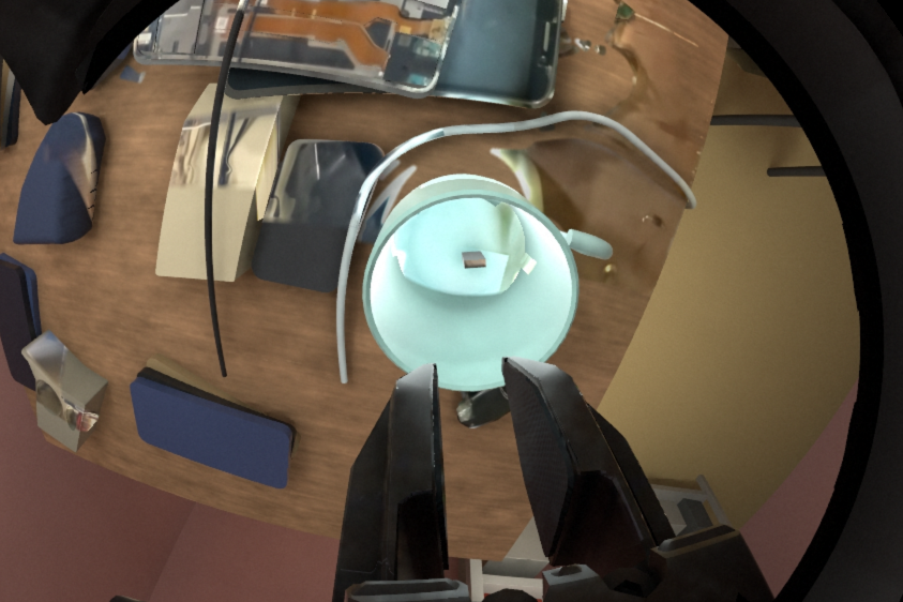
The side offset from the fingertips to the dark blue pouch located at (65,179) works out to 23.5 cm left.
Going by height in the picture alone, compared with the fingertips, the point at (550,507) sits lower.
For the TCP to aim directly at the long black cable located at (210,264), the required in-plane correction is 11.4 cm left and 0.7 cm up.
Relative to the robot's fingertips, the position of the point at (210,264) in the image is higher.
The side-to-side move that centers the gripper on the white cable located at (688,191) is 15.0 cm right.
